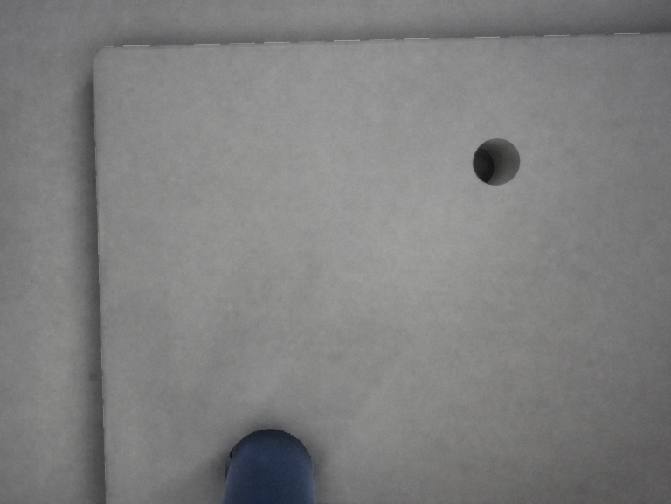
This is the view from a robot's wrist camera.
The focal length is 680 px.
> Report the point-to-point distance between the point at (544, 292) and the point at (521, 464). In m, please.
0.033 m
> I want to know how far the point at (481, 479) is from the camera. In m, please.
0.132 m
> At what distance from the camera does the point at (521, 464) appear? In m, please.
0.133 m
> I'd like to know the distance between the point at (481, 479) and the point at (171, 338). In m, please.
0.065 m
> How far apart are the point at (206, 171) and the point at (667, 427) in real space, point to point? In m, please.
0.101 m
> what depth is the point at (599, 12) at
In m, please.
0.145 m
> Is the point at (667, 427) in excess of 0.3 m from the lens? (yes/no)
no
